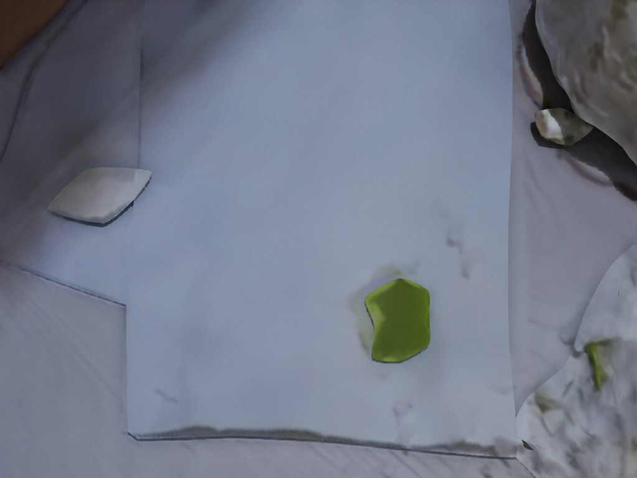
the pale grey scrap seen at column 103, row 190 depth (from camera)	580 millimeters
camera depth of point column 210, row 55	610 millimeters
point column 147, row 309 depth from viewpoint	570 millimeters
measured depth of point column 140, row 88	601 millimeters
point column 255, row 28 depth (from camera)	617 millimeters
